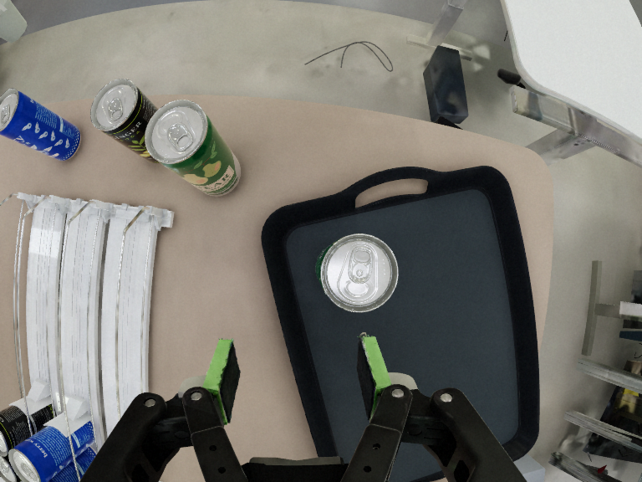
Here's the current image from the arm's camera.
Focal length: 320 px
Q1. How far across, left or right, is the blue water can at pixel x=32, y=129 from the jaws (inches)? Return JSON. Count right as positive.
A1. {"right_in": -12}

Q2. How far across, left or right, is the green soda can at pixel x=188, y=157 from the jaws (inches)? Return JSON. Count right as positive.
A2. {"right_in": -3}

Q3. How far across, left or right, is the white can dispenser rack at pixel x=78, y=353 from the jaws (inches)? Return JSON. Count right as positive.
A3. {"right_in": -11}

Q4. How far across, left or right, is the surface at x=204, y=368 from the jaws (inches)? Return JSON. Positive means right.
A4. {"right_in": -4}

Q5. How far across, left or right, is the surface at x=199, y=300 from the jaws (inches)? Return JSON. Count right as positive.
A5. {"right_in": -4}

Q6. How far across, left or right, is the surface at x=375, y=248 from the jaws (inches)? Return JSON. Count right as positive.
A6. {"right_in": 2}

